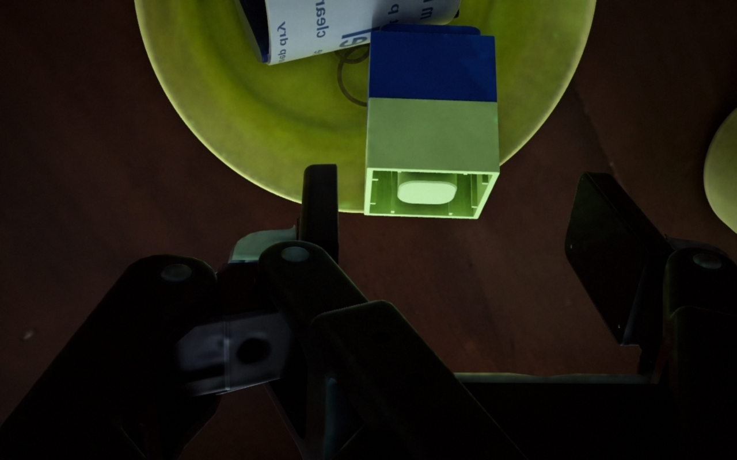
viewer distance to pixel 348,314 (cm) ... 10.0
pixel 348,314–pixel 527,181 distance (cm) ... 18.2
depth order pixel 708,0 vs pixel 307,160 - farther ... pixel 708,0
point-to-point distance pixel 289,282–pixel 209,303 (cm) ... 1.2
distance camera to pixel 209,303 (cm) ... 11.3
